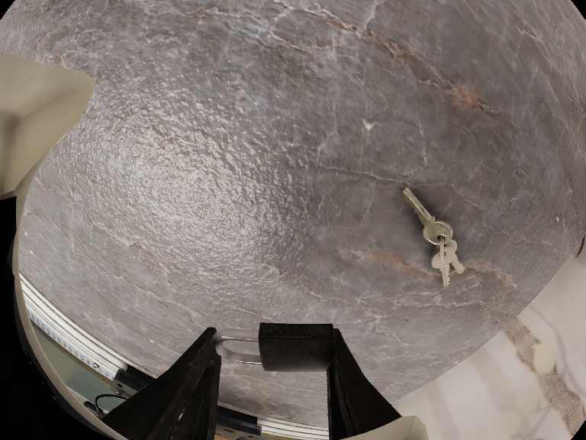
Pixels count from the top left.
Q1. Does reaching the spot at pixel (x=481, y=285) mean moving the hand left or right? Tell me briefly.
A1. Easy: right.

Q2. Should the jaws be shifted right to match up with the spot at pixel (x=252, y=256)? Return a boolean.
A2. False

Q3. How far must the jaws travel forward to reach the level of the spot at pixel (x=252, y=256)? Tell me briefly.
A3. Approximately 0.04 m.

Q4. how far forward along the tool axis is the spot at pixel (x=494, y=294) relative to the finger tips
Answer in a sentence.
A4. That'd be 0.04 m.

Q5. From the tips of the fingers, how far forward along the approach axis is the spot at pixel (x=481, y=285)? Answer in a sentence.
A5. The spot at pixel (x=481, y=285) is 0.04 m ahead.

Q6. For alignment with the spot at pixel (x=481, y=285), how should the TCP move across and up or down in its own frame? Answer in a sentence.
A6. Move 0.16 m right and 0.02 m down.

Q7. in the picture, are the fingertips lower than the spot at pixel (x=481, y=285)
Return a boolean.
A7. True.

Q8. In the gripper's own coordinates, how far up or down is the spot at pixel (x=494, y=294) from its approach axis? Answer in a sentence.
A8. The gripper should go 0.04 m down.

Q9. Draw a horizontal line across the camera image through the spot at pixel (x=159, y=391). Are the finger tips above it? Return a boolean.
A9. True.

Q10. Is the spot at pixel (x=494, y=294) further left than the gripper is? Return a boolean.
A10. False

